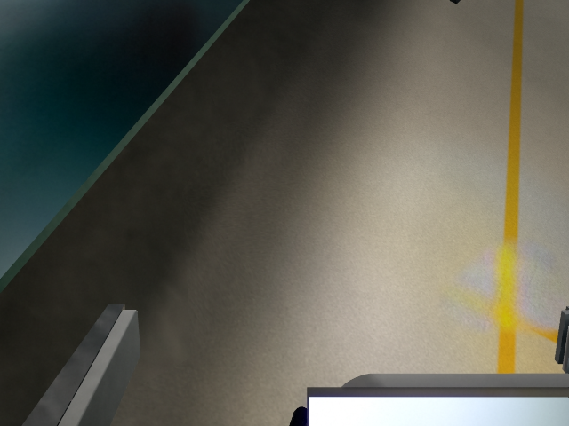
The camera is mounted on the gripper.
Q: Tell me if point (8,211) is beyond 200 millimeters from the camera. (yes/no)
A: yes
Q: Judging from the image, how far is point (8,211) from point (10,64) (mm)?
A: 156 millimeters
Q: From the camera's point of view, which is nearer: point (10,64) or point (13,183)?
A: point (13,183)
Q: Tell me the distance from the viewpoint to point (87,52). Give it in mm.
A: 566 millimeters
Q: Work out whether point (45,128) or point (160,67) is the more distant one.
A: point (160,67)
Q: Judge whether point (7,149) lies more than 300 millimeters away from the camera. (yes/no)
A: yes
